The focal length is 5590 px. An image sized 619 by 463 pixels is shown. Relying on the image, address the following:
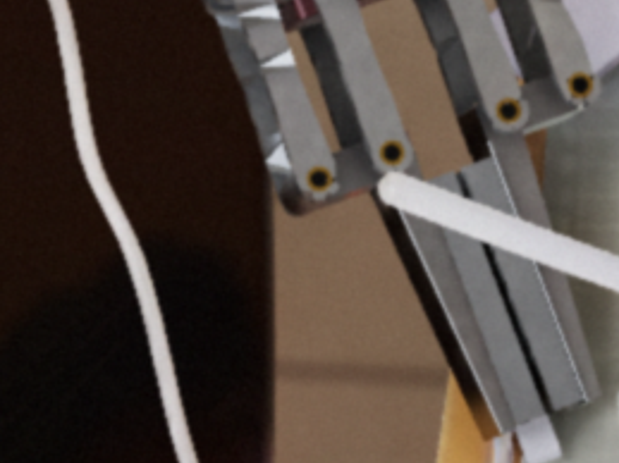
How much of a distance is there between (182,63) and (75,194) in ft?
0.209

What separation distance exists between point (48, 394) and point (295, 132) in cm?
44.9

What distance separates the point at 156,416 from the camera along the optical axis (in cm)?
172.3

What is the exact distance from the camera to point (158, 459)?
171.2 cm

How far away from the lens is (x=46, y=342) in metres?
1.745

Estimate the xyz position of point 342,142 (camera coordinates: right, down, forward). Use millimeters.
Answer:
(8, -21, 1324)

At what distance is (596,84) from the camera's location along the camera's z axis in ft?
4.293

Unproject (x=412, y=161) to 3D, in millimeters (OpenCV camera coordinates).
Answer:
(24, -16, 1304)

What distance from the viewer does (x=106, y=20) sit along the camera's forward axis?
6.004 ft

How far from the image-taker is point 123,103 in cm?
180.6

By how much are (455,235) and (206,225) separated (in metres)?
0.471

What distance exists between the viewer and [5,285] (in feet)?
5.776

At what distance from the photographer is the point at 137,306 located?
1752 millimetres

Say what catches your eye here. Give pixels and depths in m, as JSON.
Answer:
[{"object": "glue stick", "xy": [615, 278], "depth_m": 1.155}]
